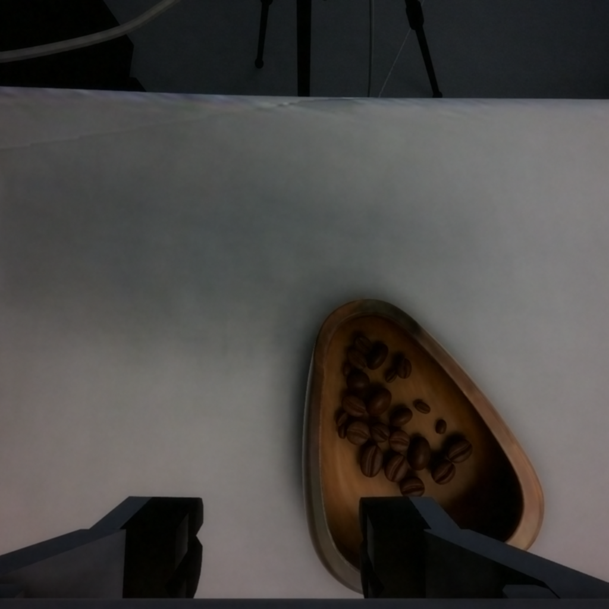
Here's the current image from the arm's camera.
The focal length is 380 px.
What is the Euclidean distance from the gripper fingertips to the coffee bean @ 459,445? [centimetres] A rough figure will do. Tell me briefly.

Roughly 8 cm.

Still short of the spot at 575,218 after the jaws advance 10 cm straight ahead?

Nope.

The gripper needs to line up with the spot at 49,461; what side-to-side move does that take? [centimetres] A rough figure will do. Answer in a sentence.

I'd say 10 cm left.

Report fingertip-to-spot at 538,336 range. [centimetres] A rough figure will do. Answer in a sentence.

That's about 12 cm.

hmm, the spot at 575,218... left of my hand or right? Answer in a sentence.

That's right.

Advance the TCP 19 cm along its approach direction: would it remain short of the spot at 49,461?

Nope.

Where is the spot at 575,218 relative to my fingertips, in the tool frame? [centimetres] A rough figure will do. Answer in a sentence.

It's 11 cm right, 9 cm up and 6 cm forward.

